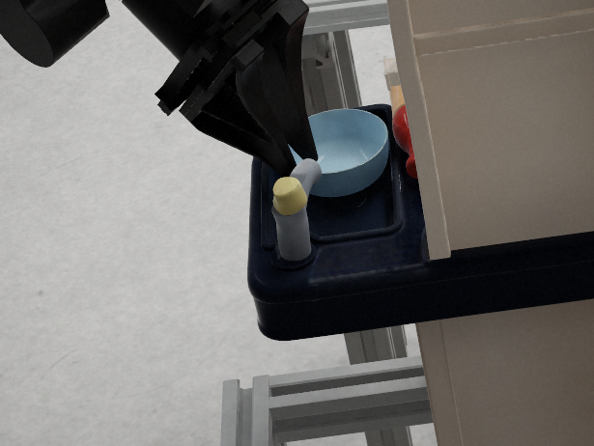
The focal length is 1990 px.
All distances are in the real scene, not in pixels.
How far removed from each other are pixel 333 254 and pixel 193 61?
0.480 feet

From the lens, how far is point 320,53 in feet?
4.908

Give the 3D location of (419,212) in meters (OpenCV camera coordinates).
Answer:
(0.077, -0.006, 1.245)

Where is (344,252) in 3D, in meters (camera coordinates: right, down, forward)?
(0.029, 0.018, 1.227)

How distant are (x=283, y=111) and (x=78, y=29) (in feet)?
0.484

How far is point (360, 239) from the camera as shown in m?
1.234

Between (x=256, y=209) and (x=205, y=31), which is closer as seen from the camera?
(x=205, y=31)

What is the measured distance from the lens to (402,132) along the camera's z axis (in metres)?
1.276

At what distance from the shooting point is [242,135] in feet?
4.186

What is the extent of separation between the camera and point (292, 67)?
4.075 ft

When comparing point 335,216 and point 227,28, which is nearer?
point 227,28

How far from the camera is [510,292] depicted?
121.5 centimetres

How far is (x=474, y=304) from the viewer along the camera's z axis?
122.1cm

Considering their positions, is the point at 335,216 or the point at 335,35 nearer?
the point at 335,216

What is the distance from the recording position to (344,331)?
1.231 m

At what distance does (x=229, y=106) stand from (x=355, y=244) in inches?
4.75

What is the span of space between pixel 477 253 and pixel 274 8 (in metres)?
0.192
